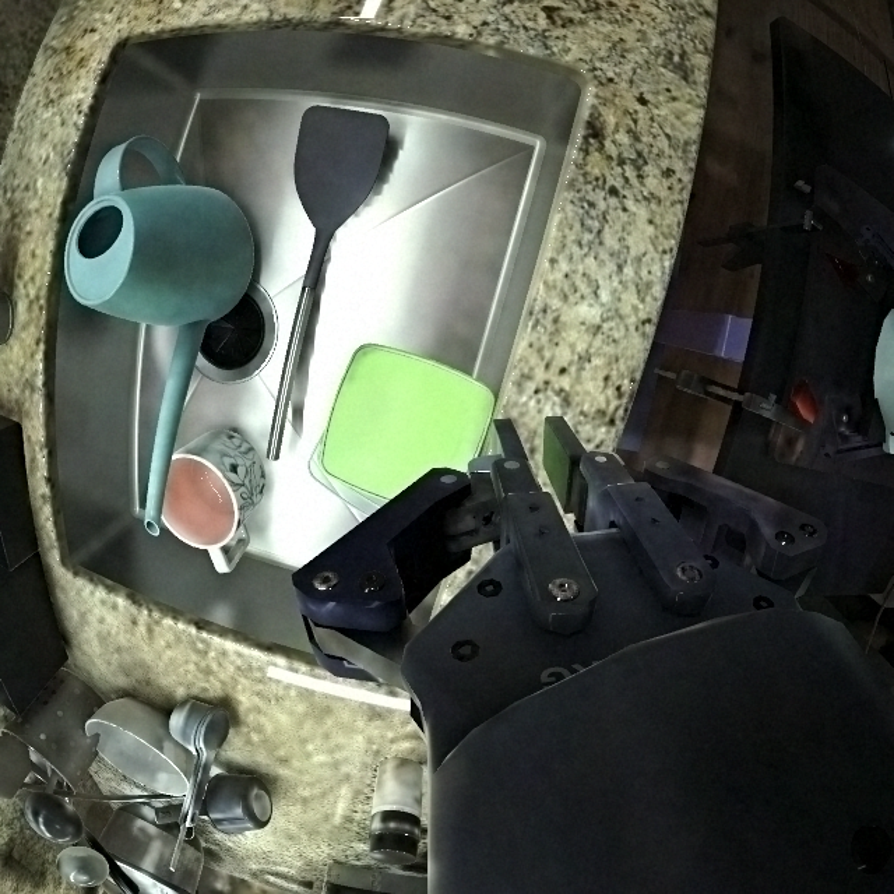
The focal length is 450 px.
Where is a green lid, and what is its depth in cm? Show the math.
Pixel: (407, 397)
Opposite edges: (331, 404), (478, 453)
Apparent span = sqrt((478 - 331)^2 + (453 - 404)^2) = 155 px
Physical span ≈ 11.1 cm
Distance from the camera = focal length * physical span / apparent span = 450 * 11.1 / 155 = 32.2 cm
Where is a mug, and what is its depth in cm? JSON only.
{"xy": [197, 499], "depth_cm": 45.7}
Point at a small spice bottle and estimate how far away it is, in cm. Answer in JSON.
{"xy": [401, 785], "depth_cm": 37.1}
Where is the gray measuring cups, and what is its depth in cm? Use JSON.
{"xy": [200, 724], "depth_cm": 34.2}
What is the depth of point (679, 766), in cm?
2.8
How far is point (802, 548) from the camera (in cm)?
8.1
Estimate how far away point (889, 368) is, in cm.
27.2
